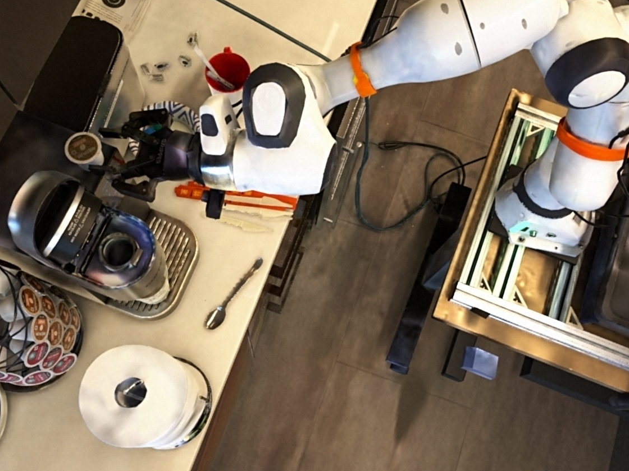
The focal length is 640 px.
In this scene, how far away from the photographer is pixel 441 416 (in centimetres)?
206.7

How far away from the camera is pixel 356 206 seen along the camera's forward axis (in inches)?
85.71

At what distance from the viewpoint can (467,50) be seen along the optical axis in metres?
0.776

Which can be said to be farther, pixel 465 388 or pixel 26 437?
pixel 465 388

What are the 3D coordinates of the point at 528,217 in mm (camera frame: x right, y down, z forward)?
(443, -37, 1335)

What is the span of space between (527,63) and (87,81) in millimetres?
1835

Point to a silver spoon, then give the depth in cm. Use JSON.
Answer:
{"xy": [213, 321], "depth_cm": 124.4}

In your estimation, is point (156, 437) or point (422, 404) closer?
point (156, 437)

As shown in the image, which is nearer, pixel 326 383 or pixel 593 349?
pixel 593 349

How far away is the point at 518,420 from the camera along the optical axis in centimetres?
207.9

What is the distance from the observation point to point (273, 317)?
2.121 meters

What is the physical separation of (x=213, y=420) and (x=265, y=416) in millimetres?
668

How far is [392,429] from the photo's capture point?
2.046 m

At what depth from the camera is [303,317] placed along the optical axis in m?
2.128

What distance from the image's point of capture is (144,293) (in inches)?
40.51

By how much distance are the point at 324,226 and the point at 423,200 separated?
1.194 feet

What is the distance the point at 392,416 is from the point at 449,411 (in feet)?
0.603

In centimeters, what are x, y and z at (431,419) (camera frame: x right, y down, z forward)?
(37.5, 58.9, 206.3)

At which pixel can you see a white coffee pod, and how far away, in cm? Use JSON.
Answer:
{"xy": [84, 148], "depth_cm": 93.0}
